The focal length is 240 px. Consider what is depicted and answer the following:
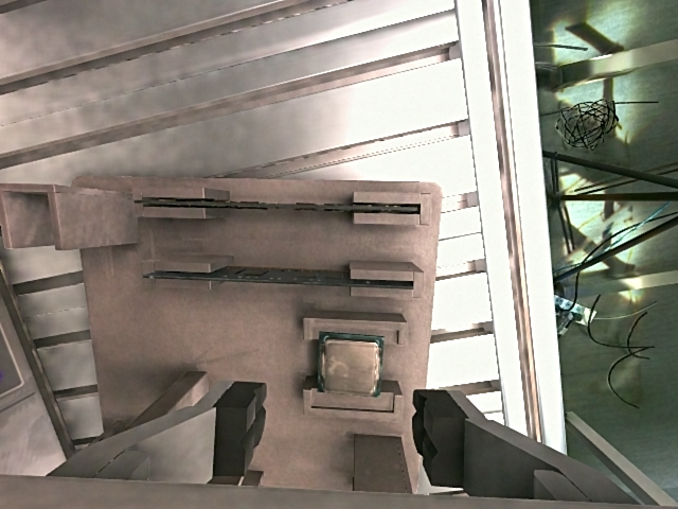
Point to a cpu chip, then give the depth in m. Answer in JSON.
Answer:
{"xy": [336, 371], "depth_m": 0.138}

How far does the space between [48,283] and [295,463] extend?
21.8 centimetres

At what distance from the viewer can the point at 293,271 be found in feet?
0.449

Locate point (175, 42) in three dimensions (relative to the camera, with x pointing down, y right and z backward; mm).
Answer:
(-128, -99, -147)

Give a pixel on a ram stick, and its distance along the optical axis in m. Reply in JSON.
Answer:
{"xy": [280, 279], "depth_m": 0.120}

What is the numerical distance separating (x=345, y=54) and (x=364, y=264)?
4.54 inches

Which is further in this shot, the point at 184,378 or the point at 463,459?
the point at 184,378

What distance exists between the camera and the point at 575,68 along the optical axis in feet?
2.638

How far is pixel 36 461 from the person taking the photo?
0.158 metres

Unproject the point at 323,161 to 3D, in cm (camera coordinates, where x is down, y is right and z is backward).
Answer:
(-5.9, -1.0, -15.4)

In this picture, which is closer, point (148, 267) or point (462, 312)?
point (148, 267)

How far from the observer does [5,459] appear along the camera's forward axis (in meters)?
0.146

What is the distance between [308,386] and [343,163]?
0.134 m

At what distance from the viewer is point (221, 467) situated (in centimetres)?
6.4

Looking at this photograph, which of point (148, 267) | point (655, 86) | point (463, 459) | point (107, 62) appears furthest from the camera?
point (655, 86)

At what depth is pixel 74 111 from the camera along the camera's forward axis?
14.5 cm

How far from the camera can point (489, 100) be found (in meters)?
0.133

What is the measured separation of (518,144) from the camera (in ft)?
0.444

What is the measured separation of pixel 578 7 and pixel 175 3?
138.7 centimetres
